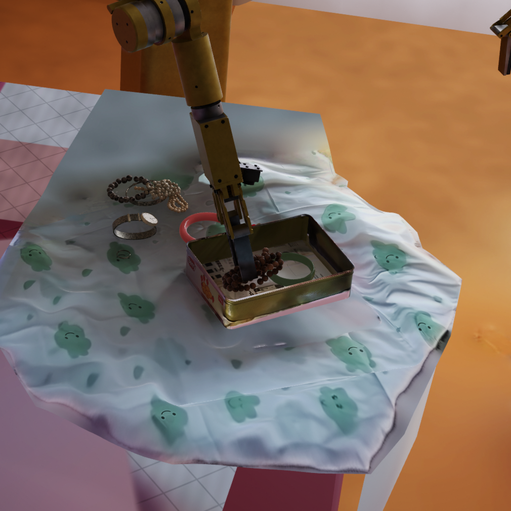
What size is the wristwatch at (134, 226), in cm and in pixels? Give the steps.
Actual size ≈ 6.4 cm
Endpoints: (112, 228), (156, 225)
Size in the image = sqrt((156 - 112)^2 + (228 - 225)^2) = 44 px
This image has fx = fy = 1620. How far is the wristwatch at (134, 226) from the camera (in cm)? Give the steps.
Distance = focal length * actual size / size in the image = 1620 * 6.4 / 44 = 235.6 cm
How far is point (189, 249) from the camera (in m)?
2.28
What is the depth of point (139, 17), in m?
2.09
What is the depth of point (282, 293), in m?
2.23
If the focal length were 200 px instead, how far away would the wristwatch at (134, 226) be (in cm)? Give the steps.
Distance = focal length * actual size / size in the image = 200 * 6.4 / 44 = 29.1 cm
